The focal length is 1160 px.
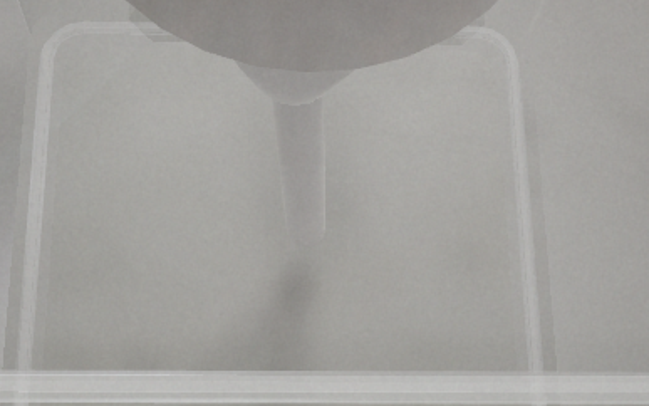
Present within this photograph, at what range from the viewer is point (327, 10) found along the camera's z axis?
57mm

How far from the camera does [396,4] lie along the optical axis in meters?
0.06

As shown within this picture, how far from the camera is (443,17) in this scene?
6.1 cm

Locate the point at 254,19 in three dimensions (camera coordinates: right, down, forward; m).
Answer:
(-0.004, -0.009, 0.058)

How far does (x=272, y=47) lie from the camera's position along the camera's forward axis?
2.40 inches

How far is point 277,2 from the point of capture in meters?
0.06

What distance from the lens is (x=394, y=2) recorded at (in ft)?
0.19

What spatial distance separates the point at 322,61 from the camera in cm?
6.2

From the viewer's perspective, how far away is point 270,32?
0.06 metres

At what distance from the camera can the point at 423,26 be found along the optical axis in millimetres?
61
